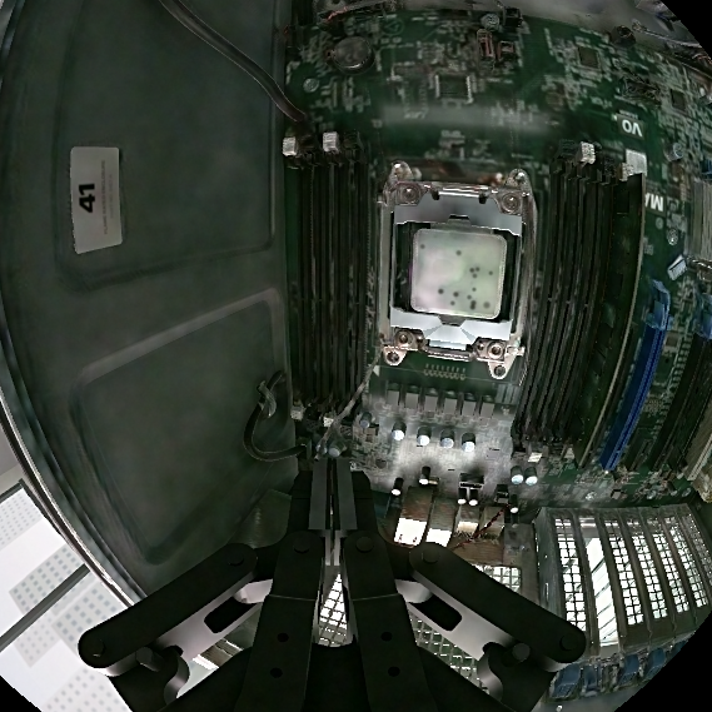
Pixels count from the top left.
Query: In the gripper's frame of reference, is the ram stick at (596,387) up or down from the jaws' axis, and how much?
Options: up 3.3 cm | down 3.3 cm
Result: up 3.3 cm
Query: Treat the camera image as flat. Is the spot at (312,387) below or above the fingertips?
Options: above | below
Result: above
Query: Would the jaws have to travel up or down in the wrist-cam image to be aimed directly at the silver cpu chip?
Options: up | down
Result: up
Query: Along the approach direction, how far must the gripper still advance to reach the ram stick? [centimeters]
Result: 0.9 cm
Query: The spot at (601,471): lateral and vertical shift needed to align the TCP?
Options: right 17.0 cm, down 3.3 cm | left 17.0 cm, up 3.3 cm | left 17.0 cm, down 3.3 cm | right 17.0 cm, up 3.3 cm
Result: right 17.0 cm, down 3.3 cm
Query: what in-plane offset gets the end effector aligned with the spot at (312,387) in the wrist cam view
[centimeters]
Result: left 1.1 cm, up 0.0 cm
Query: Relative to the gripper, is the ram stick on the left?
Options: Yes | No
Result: No
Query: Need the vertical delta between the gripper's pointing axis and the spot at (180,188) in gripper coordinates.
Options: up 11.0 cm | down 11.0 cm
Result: up 11.0 cm
